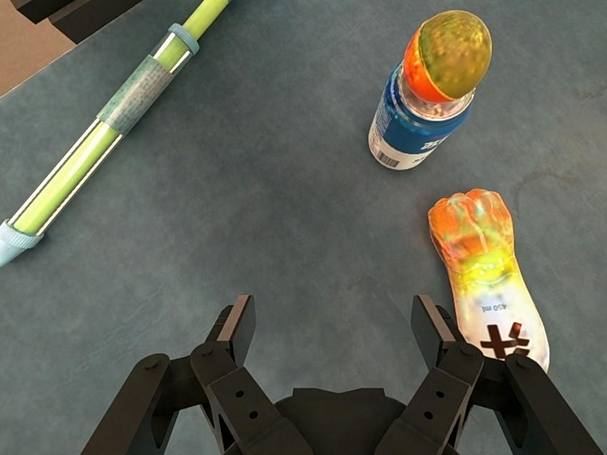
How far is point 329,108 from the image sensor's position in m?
0.315

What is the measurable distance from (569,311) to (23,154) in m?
0.593

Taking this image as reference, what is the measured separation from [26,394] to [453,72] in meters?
0.466

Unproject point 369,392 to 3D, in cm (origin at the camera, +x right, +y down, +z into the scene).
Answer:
(2.3, 5.6, 9.8)

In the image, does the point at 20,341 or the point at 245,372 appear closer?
the point at 245,372

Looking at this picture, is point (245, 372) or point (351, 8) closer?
point (245, 372)

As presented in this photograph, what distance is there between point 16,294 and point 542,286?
539 mm

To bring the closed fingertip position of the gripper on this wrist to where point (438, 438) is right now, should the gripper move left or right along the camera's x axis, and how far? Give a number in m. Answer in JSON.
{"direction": "right", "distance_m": 0.019}

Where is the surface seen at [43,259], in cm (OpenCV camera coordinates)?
(-26.7, 3.3, 32.7)

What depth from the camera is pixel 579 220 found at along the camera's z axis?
11.18 inches

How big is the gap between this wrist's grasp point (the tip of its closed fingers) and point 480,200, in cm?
16.3

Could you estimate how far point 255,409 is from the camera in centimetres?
8.7

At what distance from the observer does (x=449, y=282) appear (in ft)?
0.952

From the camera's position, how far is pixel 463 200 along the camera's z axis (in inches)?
9.40

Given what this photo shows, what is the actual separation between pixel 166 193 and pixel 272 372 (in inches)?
8.45

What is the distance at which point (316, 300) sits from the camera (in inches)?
11.81

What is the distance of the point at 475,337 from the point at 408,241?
10.5 centimetres

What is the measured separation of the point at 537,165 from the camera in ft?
0.958

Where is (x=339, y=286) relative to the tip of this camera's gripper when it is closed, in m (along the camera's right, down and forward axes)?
(0.020, 0.018, 0.135)

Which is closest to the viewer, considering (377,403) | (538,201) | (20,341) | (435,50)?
(377,403)

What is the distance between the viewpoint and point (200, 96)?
328 mm

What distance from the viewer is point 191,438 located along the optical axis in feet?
0.983

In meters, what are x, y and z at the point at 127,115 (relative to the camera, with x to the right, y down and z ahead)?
(-0.174, -0.112, 0.308)

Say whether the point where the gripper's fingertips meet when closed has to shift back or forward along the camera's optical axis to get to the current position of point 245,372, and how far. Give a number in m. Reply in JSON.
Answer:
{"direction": "back", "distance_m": 0.064}

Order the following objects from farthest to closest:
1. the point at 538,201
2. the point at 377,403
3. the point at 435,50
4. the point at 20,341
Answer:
the point at 20,341
the point at 538,201
the point at 435,50
the point at 377,403

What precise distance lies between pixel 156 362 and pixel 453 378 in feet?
0.341
